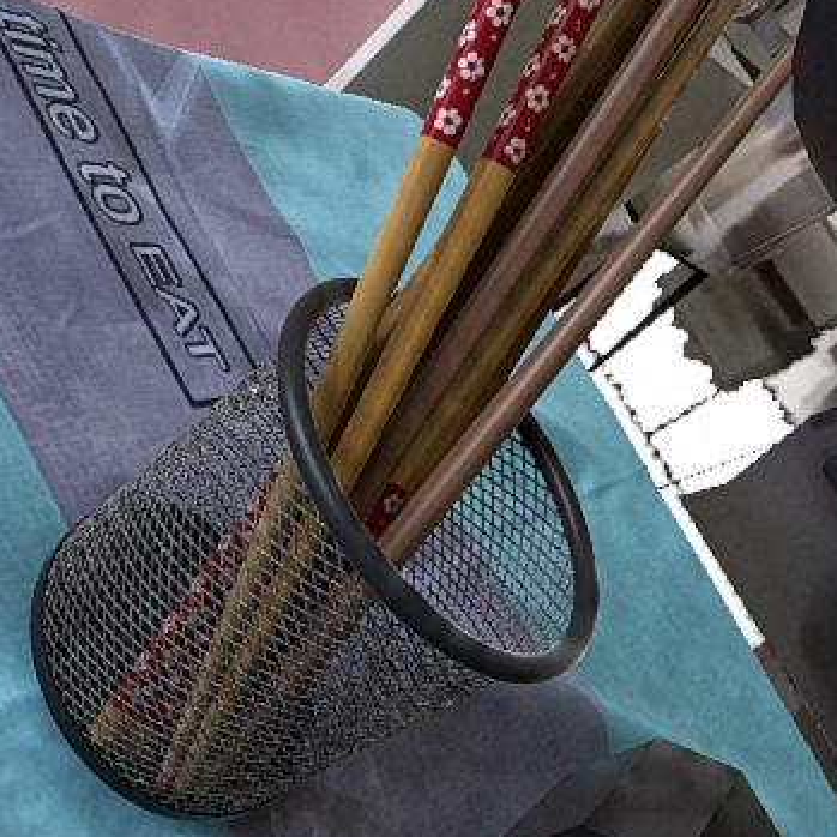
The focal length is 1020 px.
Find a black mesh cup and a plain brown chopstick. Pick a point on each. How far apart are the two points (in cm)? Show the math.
Black mesh cup: pixel (147, 557), depth: about 26.9 cm
Plain brown chopstick: pixel (500, 413), depth: about 22.6 cm
Difference across the image: about 9.3 cm
Depth difference = 26.9 - 22.6 = 4.3 cm
Straight-line distance = sqrt(difference across the image^2 + depth difference^2) = sqrt(9.3^2 + 4.3^2) = 10.2 cm
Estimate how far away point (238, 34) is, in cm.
80.5
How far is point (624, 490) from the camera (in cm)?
52.8
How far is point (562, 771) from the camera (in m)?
0.36
